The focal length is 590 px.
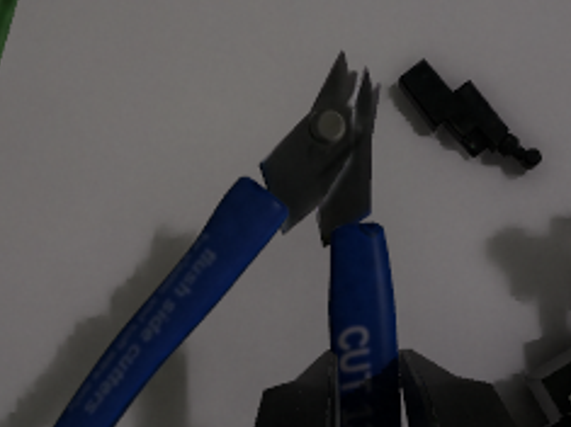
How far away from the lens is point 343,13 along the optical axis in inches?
9.16

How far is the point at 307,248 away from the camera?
214mm

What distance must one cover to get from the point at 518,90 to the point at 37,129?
0.591ft

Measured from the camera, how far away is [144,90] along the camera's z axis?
234 mm

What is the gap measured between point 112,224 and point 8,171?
45mm

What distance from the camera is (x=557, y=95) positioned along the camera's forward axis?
0.713ft

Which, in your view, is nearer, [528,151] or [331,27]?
[528,151]

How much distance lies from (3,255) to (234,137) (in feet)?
0.311

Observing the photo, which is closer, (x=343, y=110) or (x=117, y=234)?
(x=343, y=110)

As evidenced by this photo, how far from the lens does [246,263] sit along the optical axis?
13.3cm

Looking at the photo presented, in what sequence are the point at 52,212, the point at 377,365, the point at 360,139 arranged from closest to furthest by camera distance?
the point at 377,365
the point at 360,139
the point at 52,212

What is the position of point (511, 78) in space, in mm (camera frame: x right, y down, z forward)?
(85, -49, 221)

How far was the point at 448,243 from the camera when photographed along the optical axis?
0.209 m

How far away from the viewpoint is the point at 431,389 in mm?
95

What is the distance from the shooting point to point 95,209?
0.225m

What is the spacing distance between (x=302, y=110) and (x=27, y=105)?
0.340ft

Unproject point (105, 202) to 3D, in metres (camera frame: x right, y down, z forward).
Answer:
(-0.065, -0.003, 0.225)
